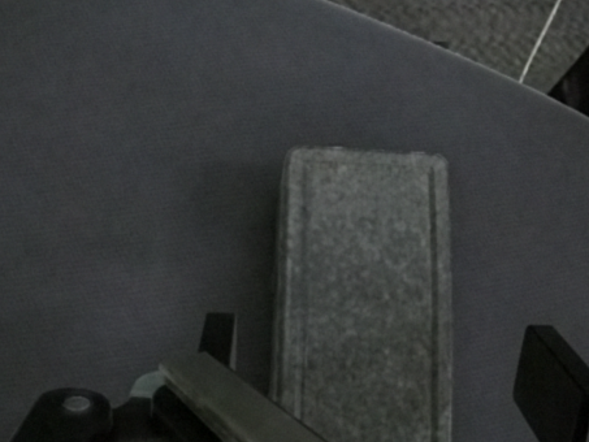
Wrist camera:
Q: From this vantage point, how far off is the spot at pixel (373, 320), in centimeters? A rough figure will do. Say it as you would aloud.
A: Nineteen centimetres
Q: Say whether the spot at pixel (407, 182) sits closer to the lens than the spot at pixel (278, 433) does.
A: No
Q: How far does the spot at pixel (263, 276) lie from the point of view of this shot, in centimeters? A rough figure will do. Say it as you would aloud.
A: Twenty-two centimetres
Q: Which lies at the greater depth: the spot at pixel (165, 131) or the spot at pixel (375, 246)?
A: The spot at pixel (165, 131)
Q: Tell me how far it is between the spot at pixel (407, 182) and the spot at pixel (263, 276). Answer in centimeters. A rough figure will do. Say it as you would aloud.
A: Five centimetres
